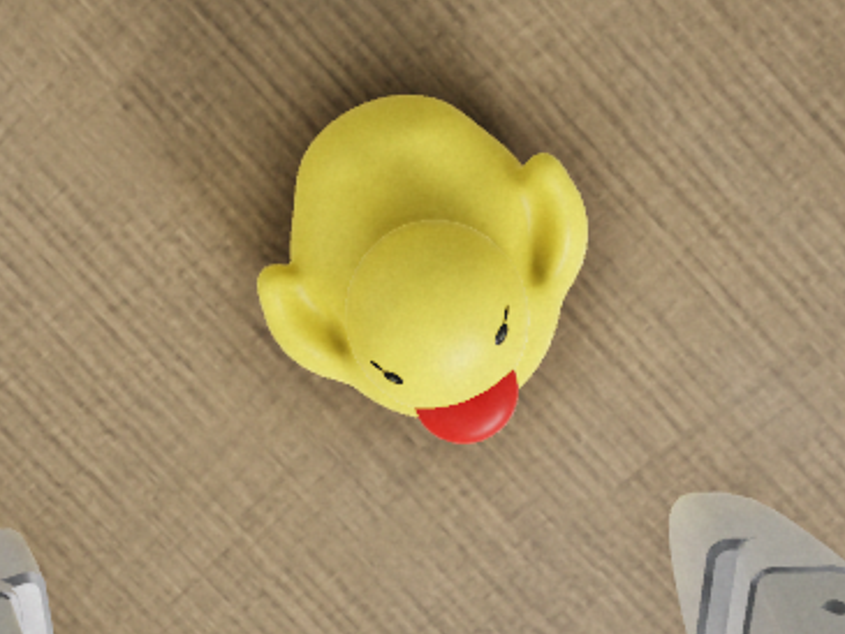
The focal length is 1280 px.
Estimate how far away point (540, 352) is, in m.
0.130
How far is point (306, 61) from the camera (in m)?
0.138
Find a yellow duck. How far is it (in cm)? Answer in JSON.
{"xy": [443, 336], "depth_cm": 11.3}
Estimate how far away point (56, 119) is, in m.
0.141
